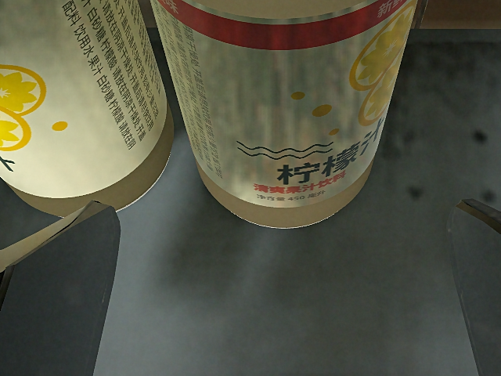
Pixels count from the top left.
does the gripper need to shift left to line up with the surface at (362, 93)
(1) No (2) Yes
1
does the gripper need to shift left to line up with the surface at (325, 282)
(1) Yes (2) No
2
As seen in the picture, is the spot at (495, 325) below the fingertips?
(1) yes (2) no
1
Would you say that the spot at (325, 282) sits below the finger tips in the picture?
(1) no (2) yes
2
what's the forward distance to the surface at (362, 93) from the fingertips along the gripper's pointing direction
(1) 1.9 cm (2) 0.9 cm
1
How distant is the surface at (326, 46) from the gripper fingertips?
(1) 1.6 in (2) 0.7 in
1
